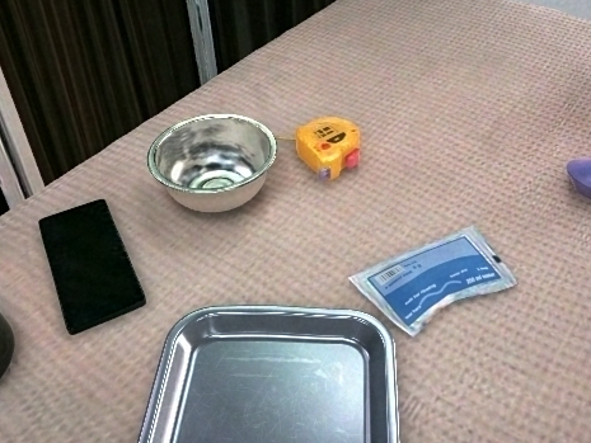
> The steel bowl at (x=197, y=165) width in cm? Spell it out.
Thirteen centimetres.
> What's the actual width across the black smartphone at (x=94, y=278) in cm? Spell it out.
Seven centimetres.
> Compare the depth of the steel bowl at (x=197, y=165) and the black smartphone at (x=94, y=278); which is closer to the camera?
The black smartphone.
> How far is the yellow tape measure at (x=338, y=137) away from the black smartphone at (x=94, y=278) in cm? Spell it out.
Thirty centimetres.
